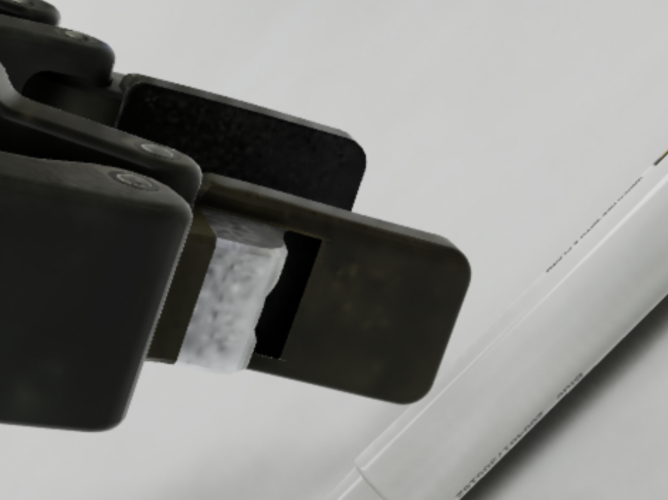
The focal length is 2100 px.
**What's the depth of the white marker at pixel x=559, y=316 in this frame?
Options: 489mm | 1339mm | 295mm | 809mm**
295mm

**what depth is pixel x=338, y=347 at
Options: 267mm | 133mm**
267mm

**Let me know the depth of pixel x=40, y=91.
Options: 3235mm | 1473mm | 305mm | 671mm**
305mm

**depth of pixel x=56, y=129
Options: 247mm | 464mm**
247mm

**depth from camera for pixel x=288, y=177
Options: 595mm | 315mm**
315mm

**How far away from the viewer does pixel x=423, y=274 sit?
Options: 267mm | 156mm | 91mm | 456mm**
267mm

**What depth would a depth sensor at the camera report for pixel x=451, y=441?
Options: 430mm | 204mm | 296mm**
296mm

